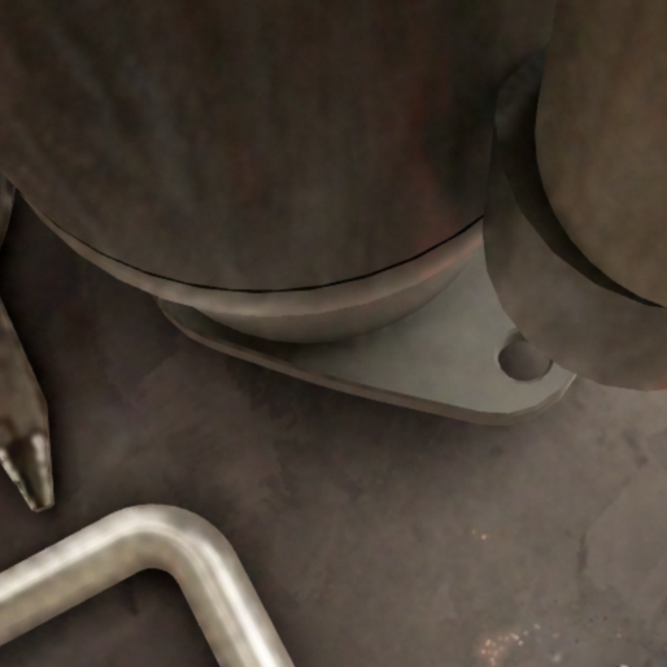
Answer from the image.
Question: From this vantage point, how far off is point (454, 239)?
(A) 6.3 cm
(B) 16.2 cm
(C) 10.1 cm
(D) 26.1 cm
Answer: D

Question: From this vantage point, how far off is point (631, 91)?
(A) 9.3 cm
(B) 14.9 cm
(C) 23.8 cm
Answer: B

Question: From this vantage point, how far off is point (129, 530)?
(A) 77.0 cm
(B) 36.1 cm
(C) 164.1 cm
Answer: B

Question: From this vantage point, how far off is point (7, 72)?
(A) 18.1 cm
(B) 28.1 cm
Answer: A

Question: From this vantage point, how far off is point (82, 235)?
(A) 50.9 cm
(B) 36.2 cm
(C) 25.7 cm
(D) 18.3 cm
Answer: C

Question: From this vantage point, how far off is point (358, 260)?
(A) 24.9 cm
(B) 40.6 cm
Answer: A

